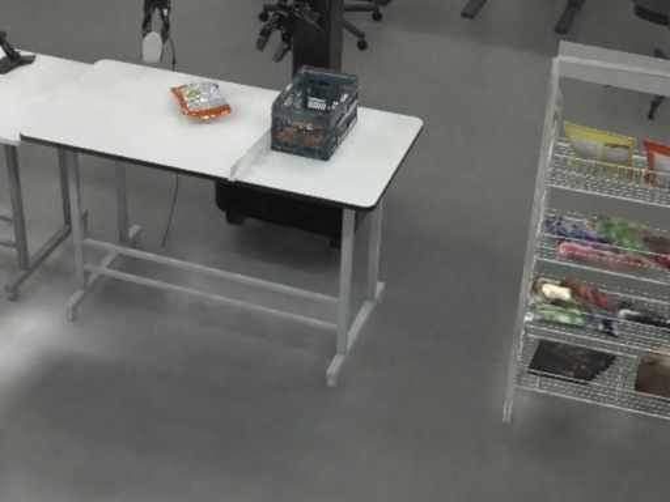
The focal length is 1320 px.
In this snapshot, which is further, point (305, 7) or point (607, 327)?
point (305, 7)

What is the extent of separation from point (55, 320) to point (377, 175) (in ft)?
4.418

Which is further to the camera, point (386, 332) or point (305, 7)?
point (386, 332)

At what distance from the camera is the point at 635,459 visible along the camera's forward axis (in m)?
4.185

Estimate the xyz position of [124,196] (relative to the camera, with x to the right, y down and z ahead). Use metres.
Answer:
(-0.772, -0.200, 4.866)

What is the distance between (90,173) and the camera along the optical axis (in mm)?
5544

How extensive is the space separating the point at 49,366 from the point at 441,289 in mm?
1457

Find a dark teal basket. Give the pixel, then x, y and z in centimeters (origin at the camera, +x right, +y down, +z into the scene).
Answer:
(284, 145), at (-16.2, -33.9, 425.3)

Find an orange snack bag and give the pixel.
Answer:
[198,94]

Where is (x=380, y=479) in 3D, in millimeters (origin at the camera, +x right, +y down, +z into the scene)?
(139, 704, 4077)

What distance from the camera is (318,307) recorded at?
189.15 inches

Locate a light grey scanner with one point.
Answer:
(149, 50)

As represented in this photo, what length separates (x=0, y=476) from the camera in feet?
13.240

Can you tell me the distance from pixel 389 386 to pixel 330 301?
1.189 ft

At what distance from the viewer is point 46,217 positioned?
524.9 cm

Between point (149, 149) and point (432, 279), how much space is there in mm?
1297

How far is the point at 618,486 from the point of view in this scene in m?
4.080

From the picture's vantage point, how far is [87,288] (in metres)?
4.719

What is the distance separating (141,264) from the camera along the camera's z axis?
4998 mm

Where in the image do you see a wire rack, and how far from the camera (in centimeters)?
[615, 62], 350.7 centimeters

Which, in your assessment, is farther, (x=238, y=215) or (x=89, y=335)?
(x=238, y=215)

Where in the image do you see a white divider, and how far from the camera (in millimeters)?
(261, 144), 4227 millimeters
